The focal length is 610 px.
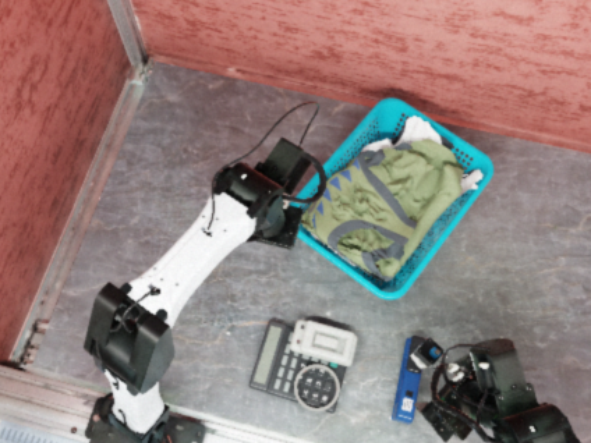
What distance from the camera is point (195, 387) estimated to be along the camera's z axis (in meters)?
1.096

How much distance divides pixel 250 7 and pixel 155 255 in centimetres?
51.4

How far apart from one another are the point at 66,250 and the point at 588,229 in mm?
1062

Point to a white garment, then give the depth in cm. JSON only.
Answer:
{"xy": [416, 133], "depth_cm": 118.8}

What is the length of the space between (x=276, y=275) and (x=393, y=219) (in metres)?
0.249

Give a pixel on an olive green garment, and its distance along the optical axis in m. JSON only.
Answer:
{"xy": [368, 226], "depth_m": 1.112}

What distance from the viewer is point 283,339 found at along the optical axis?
1119mm

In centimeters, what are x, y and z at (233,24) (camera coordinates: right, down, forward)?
(-12.6, -39.9, 123.0)

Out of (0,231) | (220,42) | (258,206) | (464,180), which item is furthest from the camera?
(220,42)

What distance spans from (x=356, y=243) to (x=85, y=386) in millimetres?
555

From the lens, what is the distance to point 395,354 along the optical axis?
1124 mm

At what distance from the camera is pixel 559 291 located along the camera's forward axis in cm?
117.4

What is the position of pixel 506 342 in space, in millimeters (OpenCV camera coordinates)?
(285, 163, 825)

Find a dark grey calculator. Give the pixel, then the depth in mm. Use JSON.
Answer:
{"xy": [279, 358], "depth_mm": 1105}

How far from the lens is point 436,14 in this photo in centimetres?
106.0

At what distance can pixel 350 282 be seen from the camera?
1.175 meters

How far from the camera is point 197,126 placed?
1.301 m

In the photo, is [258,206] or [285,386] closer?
[258,206]

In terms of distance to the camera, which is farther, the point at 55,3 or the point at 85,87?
the point at 85,87

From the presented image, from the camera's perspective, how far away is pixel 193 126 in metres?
1.301
